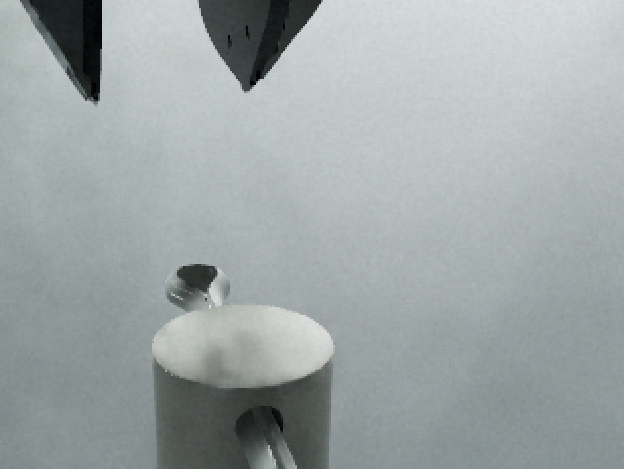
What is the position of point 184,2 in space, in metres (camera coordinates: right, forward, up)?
(-0.068, 0.617, 0.121)

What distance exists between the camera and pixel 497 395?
24.5cm

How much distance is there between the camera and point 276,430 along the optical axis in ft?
0.379

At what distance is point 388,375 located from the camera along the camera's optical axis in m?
0.251

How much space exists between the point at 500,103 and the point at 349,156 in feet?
0.279

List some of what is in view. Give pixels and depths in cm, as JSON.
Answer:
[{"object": "silver cotter pin", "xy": [266, 460], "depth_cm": 11.0}]

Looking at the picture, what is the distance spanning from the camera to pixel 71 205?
34.3cm

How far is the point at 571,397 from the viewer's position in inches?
9.64

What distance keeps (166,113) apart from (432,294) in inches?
6.91

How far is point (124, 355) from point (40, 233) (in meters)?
0.080

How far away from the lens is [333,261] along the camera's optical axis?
0.308 m

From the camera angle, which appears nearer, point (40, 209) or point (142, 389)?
point (142, 389)

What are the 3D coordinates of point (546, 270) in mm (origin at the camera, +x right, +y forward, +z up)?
(60, 305, -10)

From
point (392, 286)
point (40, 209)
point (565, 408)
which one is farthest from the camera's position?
point (40, 209)

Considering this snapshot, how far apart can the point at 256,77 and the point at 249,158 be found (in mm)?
231

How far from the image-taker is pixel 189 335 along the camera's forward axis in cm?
12.6

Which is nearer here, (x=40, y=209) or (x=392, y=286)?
(x=392, y=286)

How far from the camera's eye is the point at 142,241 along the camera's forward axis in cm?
31.9
